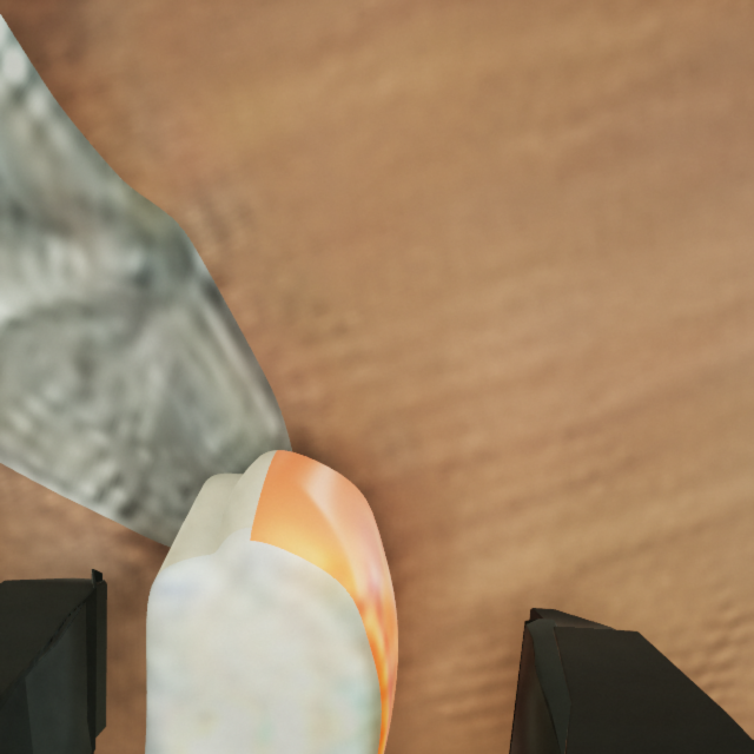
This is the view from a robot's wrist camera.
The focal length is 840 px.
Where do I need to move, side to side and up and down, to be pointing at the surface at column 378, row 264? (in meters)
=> 0.009 m right; 0.047 m up
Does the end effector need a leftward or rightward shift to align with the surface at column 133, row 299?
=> left
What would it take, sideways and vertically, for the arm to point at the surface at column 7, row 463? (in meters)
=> 0.041 m left; 0.020 m up
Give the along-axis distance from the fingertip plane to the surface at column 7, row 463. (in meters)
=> approximately 0.014 m
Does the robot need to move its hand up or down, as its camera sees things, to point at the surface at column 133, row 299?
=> up
